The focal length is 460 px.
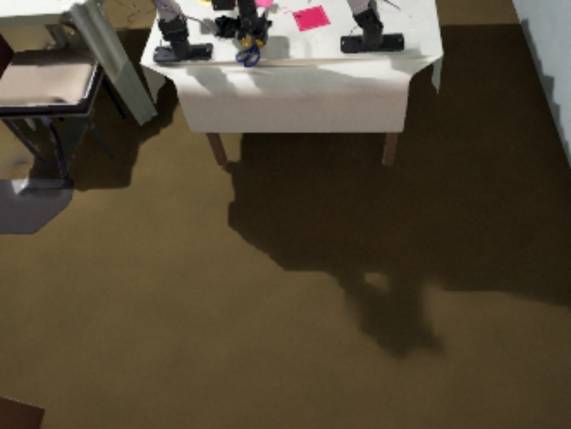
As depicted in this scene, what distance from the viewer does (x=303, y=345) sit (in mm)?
1756

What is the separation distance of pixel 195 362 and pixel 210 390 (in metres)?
0.119

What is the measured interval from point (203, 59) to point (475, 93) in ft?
4.732

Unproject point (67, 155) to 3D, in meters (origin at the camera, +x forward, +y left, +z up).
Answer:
(2.347, 1.106, 0.300)

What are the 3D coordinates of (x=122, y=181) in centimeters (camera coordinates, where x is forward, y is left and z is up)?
(222.8, 78.3, 16.0)

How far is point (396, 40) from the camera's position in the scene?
144.2cm

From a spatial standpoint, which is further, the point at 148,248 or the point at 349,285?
the point at 148,248

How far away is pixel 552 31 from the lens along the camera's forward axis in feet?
6.975

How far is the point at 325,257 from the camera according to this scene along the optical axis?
1.923 meters

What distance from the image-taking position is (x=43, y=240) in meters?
2.108

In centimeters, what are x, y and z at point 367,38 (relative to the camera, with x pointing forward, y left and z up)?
(141.1, -25.2, 54.5)

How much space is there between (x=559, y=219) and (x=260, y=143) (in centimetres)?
134.7

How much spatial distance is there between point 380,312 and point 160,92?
1.645m

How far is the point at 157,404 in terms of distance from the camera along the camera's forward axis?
1.707 meters

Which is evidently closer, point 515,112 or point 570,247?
point 570,247

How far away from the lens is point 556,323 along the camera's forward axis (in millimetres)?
1701

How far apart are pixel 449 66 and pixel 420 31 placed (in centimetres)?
102.4

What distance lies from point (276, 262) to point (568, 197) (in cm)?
125.8

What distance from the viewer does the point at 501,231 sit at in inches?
74.76

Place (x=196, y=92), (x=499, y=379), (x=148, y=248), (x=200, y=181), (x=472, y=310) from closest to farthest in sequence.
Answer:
(x=196, y=92) < (x=499, y=379) < (x=472, y=310) < (x=148, y=248) < (x=200, y=181)

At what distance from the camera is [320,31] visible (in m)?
1.522

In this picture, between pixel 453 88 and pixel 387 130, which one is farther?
pixel 453 88

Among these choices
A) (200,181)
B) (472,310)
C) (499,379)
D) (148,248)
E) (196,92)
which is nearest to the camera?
(196,92)
